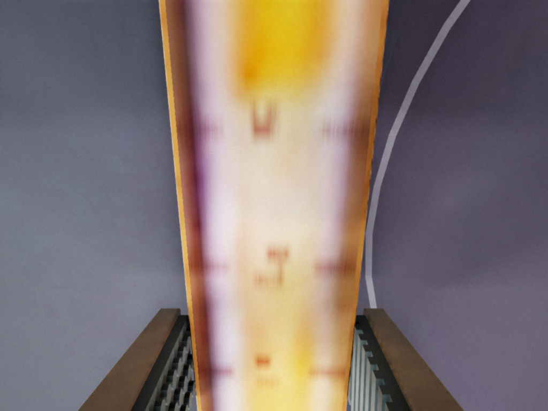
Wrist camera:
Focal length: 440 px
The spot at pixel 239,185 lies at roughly 74 mm from the camera.
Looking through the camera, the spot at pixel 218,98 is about 68 mm away.
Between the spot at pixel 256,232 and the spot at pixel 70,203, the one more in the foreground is the spot at pixel 256,232.
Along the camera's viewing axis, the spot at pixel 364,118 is 69 mm out.
